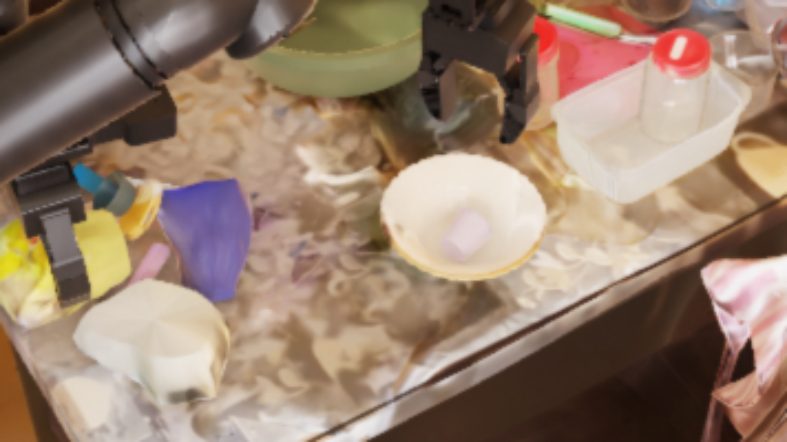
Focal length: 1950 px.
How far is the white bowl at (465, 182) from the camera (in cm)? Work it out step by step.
Real size: about 15.7 cm
Edge pixels: (380, 216), (548, 216)
Size in pixels = 548 - 380 = 168 px
Depth = focal length * real size / size in pixels = 1950 * 15.7 / 168 = 182.2 cm
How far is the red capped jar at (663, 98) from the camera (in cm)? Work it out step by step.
Real size: about 6.3 cm
Edge pixels: (641, 95), (704, 104)
Size in pixels = sqrt((704 - 641)^2 + (104 - 95)^2) = 64 px
Depth = focal length * real size / size in pixels = 1950 * 6.3 / 64 = 192.0 cm
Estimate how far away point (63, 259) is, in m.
1.683
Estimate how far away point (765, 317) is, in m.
1.730
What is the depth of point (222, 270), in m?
1.797
